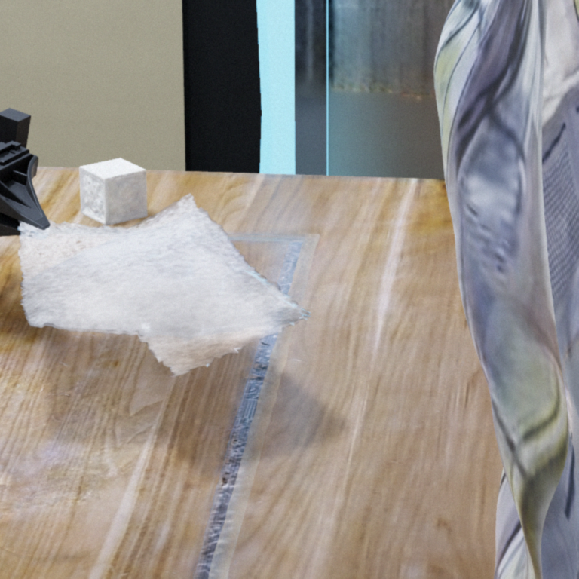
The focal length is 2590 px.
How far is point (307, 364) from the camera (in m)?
2.365
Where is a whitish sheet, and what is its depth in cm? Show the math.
Position in the image: (127, 280)
Edges: (23, 310), (258, 272)
Size in the image = √((258 − 23)² + (310 − 272)²) = 238 px
True size ≈ 22.0 cm
Depth = focal length × true size / size in the image = 2590 × 22.0 / 238 = 239.4 cm
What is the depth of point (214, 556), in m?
1.999
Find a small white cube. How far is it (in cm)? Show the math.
Position in the image: (120, 187)
Edges: (80, 193), (146, 190)
Size in the image = √((146 − 80)² + (193 − 190)²) = 66 px
True size ≈ 7.4 cm
Depth = focal length × true size / size in the image = 2590 × 7.4 / 66 = 290.4 cm
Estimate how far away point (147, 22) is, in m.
4.027
